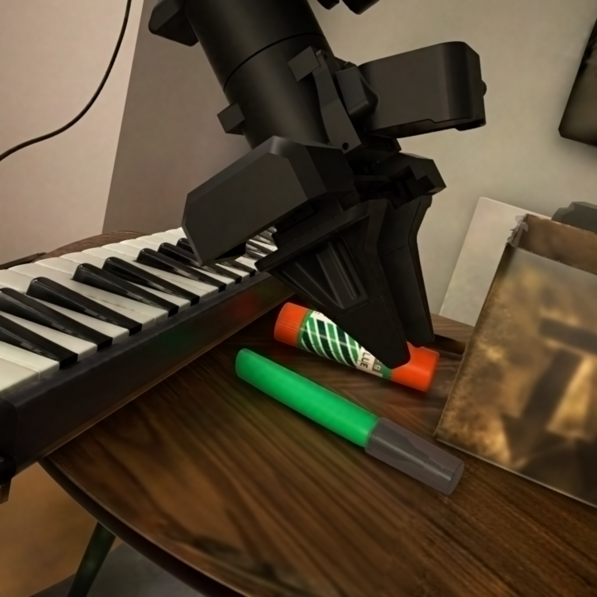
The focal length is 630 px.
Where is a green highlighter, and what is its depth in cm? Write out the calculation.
Pixel: (346, 425)
Edges: (295, 410), (311, 381)
Span in the image = √((311 - 295)² + (410 - 381)²) = 33 px
Actual span ≈ 1.7 cm
Depth = focal length × actual span / span in the image = 630 × 1.7 / 33 = 32.5 cm
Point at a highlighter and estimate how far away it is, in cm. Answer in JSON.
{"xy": [448, 347], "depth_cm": 46.0}
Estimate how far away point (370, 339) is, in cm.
28.7
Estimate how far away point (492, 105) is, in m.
2.022
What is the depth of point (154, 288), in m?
0.323
